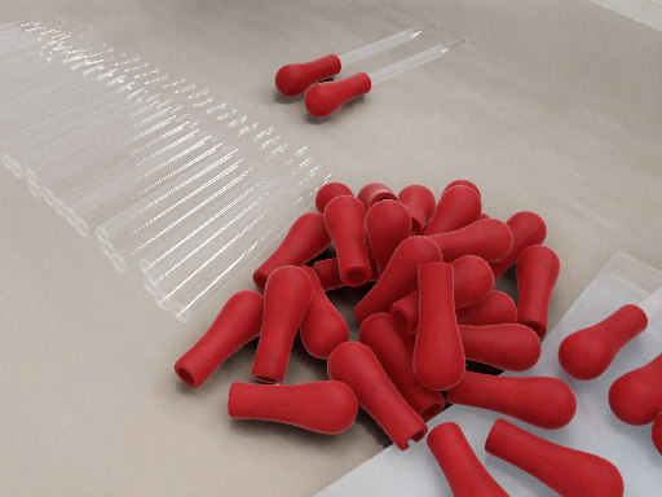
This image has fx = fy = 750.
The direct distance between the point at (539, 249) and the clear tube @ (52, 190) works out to 18.4 centimeters.
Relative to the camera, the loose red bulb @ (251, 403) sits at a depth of 21.6 centimeters.
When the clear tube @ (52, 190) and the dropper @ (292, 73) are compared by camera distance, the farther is the dropper.
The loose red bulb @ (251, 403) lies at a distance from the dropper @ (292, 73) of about 18.5 centimeters.
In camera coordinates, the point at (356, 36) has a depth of 41.2 centimeters.
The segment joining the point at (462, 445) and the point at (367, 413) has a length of 3.4 centimeters.
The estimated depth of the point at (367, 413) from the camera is 22.8 centimeters.
